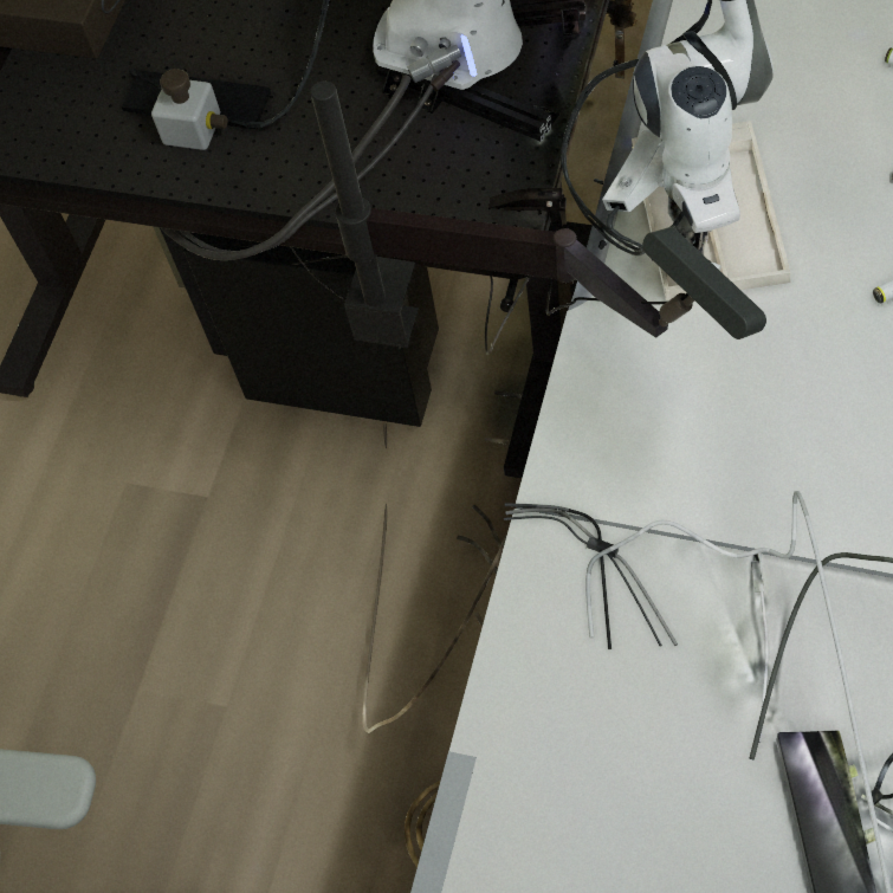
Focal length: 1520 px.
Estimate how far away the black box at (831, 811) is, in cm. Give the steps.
Real size: about 7.5 cm
Endpoints: (794, 820), (857, 805)
Size in the image = sqrt((857 - 794)^2 + (820 - 805)^2) = 65 px
Distance from the camera = focal length * real size / size in the image = 1520 * 7.5 / 65 = 175.4 cm
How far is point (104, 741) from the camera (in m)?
2.633
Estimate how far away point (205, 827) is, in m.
2.549
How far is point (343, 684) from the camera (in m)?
2.665
